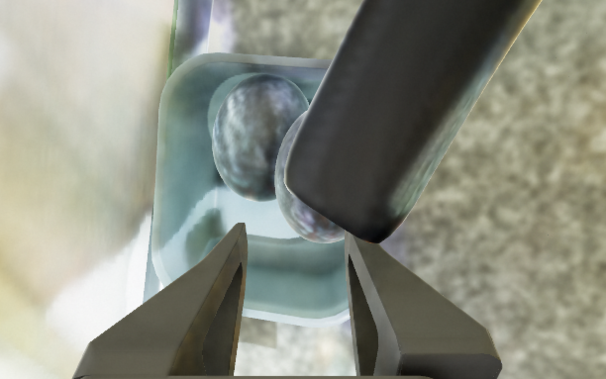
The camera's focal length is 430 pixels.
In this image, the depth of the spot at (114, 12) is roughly 16.5 centimeters.
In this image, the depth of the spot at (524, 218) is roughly 20.2 centimeters.
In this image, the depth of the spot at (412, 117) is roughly 8.4 centimeters.
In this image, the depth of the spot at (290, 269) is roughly 22.1 centimeters.
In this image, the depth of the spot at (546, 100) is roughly 19.4 centimeters.
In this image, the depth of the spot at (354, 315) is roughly 13.7 centimeters.
